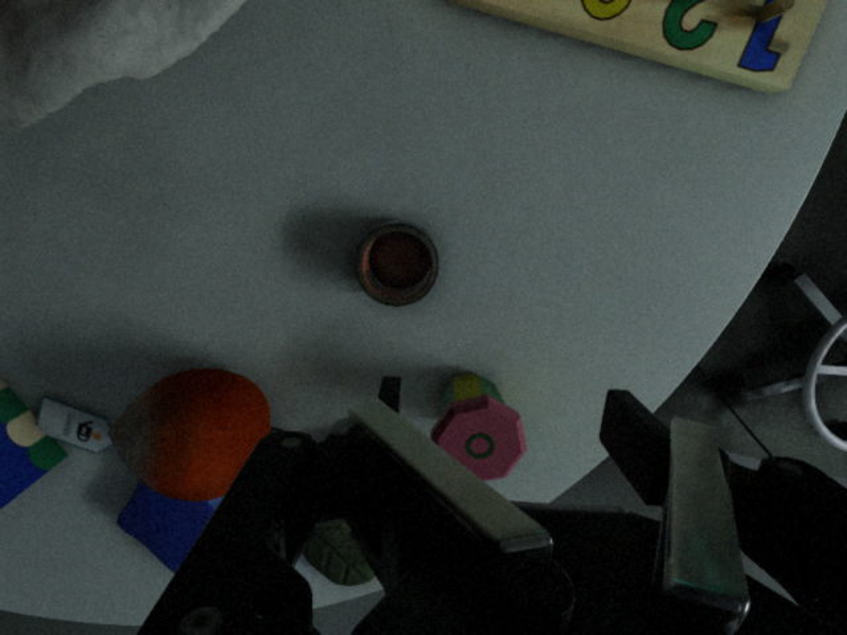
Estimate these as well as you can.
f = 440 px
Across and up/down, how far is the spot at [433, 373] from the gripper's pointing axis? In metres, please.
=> Left: 0.022 metres, down: 0.038 metres
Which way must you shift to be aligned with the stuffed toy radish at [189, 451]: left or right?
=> Left
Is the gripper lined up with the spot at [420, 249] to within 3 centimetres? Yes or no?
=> No
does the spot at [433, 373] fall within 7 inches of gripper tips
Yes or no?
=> Yes
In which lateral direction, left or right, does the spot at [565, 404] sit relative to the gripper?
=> Right
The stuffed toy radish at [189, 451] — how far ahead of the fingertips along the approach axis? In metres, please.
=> Roughly 0.041 metres
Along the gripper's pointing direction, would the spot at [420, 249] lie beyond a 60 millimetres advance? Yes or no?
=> Yes
